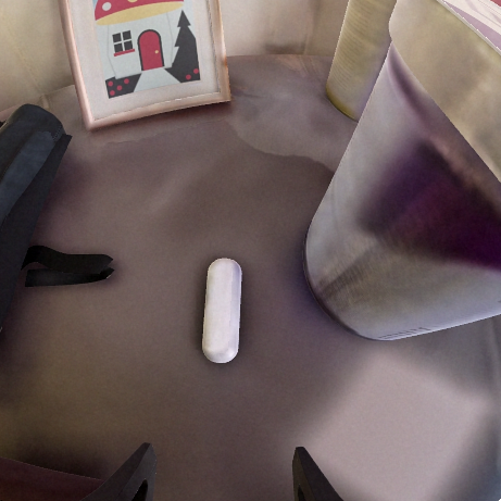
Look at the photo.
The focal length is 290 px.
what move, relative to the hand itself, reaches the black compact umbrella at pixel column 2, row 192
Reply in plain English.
17.5 cm left, 9.9 cm up and 10.5 cm forward in the hand's frame.
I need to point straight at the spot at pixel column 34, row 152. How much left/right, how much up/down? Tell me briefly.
The offset is 16.8 cm left and 12.8 cm up.
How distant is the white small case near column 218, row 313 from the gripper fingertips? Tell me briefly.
Distance is 9.5 cm.
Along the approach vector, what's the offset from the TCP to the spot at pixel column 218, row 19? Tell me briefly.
19.8 cm ahead.
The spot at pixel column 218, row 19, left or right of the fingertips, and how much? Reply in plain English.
1.4 cm left to line up with the spot at pixel column 218, row 19.
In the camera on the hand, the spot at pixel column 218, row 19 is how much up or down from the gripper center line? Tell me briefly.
25.0 cm up.
